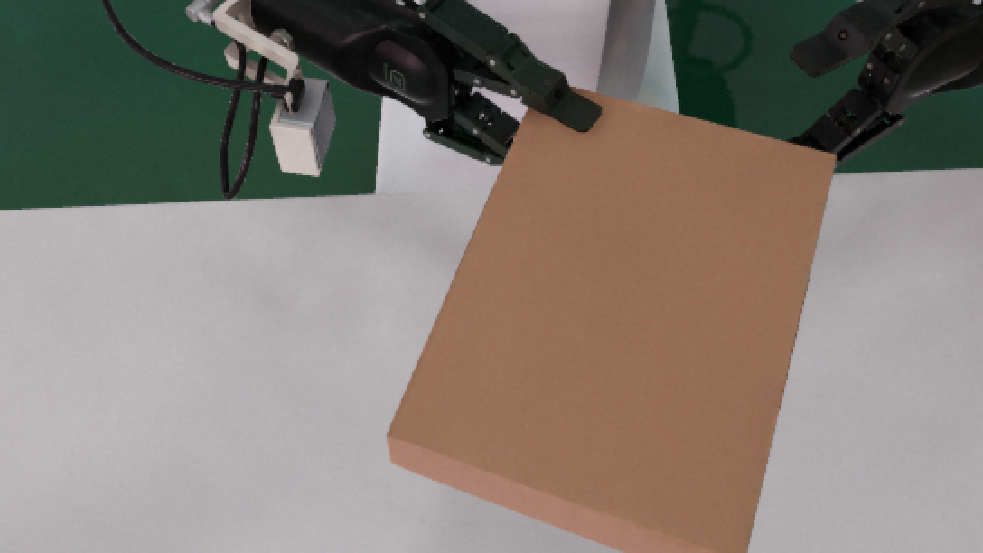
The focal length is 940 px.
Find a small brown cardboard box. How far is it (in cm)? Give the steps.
Location: (600, 281)
Opposite edges: (450, 285), (787, 373)
Size in the image = √((787 - 450)² + (373 - 285)²) = 348 px
Real size ≈ 17.4 cm
Depth = focal length × real size / size in the image = 940 × 17.4 / 348 = 47.0 cm
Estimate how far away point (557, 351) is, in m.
0.472
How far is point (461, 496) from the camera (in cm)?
68.0
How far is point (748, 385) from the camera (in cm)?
45.9
